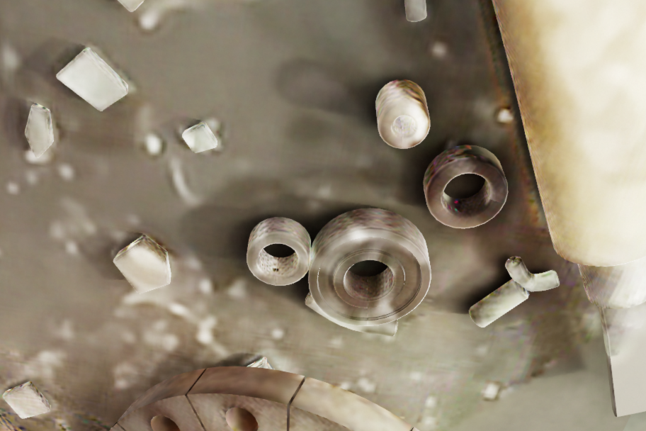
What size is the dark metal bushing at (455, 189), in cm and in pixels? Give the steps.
Physical size ≈ 1.8 cm
Edge pixels: (426, 200), (503, 172)
Size in the image = √((503 - 426)² + (200 - 172)²) = 82 px
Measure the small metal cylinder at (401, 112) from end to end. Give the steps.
Physical size ≈ 1.6 cm
Edge pixels: (398, 79), (406, 148)
Size in the image = √((406 - 398)² + (148 - 79)²) = 69 px
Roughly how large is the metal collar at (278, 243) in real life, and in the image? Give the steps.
Physical size ≈ 1.7 cm
Edge pixels: (278, 217), (278, 285)
Size in the image = 285 - 217 = 68 px
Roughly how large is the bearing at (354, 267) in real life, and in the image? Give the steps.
Physical size ≈ 3.0 cm
Edge pixels: (308, 271), (429, 261)
Size in the image = √((429 - 308)² + (271 - 261)²) = 121 px
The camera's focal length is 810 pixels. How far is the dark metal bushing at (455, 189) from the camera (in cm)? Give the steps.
Depth = focal length · physical size / size in the image = 810 · 1.8 / 82 = 17.8 cm
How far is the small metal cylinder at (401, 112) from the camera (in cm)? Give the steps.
Depth = focal length · physical size / size in the image = 810 · 1.6 / 69 = 18.8 cm
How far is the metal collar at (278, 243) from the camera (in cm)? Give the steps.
Depth = focal length · physical size / size in the image = 810 · 1.7 / 68 = 20.2 cm
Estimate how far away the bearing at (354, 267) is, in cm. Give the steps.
Depth = focal length · physical size / size in the image = 810 · 3.0 / 121 = 20.1 cm
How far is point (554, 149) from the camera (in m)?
0.16
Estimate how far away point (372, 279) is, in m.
0.21
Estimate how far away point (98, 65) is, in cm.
17.9
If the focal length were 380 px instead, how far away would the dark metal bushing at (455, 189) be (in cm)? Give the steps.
Depth = focal length · physical size / size in the image = 380 · 1.8 / 82 = 8.3 cm
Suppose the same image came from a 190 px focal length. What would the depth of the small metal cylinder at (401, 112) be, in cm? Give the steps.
Depth = focal length · physical size / size in the image = 190 · 1.6 / 69 = 4.4 cm
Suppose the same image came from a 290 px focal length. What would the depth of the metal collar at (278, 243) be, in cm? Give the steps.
Depth = focal length · physical size / size in the image = 290 · 1.7 / 68 = 7.2 cm
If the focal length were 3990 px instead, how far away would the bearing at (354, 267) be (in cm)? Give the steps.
Depth = focal length · physical size / size in the image = 3990 · 3.0 / 121 = 98.9 cm
